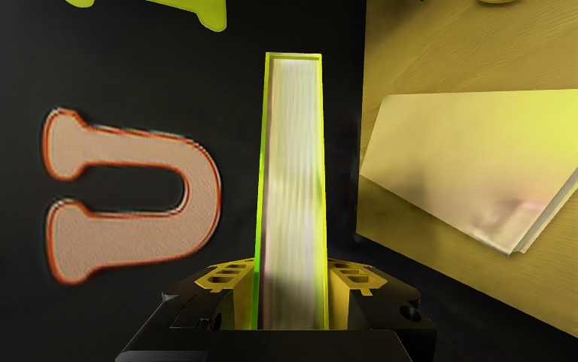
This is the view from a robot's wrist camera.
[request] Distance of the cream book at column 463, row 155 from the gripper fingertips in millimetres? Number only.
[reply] 278
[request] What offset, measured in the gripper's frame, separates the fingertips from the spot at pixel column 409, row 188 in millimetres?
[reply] right: 209, up: 17, forward: 191
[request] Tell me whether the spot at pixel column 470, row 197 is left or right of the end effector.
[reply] right
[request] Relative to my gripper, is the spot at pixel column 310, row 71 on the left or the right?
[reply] right
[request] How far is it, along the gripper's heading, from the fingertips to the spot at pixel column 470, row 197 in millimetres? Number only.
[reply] 111
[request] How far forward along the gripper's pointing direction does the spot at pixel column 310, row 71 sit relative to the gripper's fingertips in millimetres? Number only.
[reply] 15
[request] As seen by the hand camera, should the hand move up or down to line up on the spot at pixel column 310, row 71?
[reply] up
